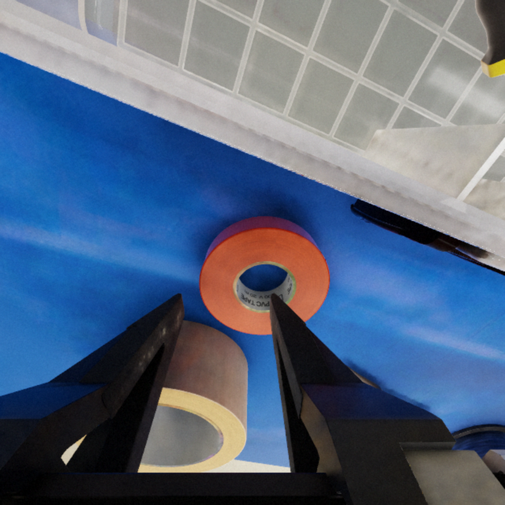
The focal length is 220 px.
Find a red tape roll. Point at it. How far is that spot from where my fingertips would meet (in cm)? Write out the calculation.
Where the fingertips would meet: pixel (226, 304), depth ≈ 12.2 cm
Red tape roll: pixel (222, 260), depth ≈ 11.9 cm
Forward = object depth - fingertip depth = 11.9 - 12.2 = -0.3 cm
Right of the fingertips ≈ -0.2 cm
Down from the fingertips ≈ -2.4 cm
Distance = sqrt(forward^2 + right^2 + down^2) = sqrt((-0.3)^2 + (-0.2)^2 + (-2.4)^2) = 2.4 cm
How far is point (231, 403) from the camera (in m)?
0.134
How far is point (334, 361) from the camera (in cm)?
7.3
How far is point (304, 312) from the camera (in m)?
0.137
